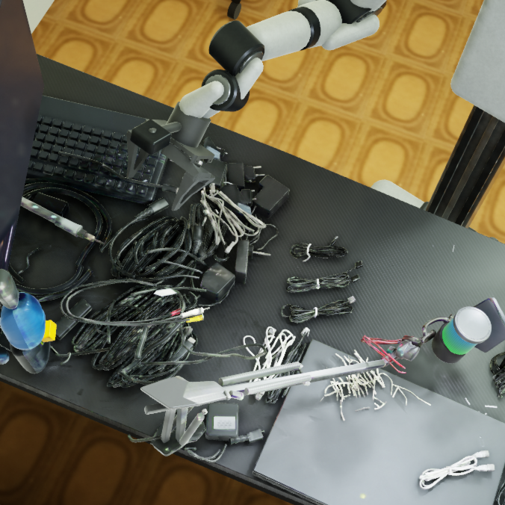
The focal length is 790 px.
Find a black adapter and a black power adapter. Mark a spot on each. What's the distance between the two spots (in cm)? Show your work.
Black adapter: at (221, 283), depth ≈ 132.9 cm
Black power adapter: at (226, 420), depth ≈ 123.3 cm
Offset in the image plane ≈ 21.5 cm
Depth offset = 132.9 - 123.3 = 9.6 cm
Distance = sqrt(offset in the image plane^2 + depth offset^2) = sqrt(21.5^2 + 9.6^2) = 23.5 cm
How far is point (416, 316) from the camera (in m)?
1.384
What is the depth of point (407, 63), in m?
2.623
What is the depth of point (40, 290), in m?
1.317
